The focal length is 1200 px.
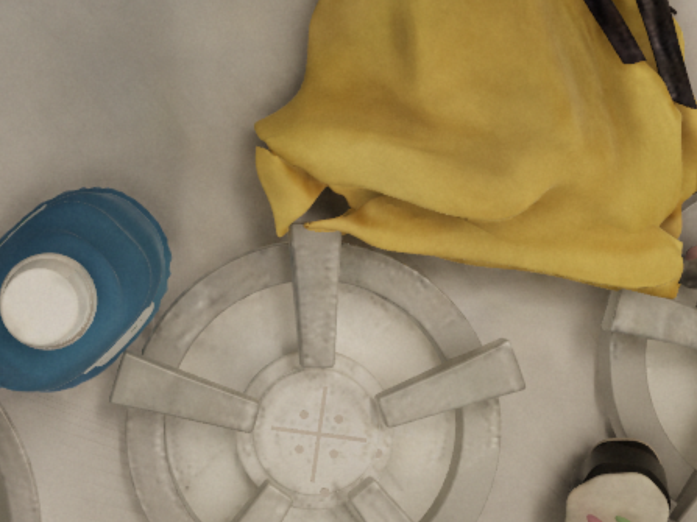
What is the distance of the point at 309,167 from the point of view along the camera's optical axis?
391 millimetres

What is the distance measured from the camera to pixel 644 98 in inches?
16.39

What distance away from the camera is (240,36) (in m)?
0.413

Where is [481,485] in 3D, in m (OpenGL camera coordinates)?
(0.045, -0.077, -0.420)

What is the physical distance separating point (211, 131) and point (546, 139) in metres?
0.115

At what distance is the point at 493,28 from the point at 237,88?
0.093 m

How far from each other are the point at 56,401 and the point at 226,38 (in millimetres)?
139

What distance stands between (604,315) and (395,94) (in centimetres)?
11.3

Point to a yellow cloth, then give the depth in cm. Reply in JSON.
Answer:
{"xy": [573, 139], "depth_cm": 37.7}

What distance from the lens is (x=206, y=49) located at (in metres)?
0.411

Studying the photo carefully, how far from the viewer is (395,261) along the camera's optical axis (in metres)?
0.413

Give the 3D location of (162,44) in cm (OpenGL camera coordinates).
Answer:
(-6.4, 7.5, -40.9)

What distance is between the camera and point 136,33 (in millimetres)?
407

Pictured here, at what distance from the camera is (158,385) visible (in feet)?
1.273

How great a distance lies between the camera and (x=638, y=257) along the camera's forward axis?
1.328 ft
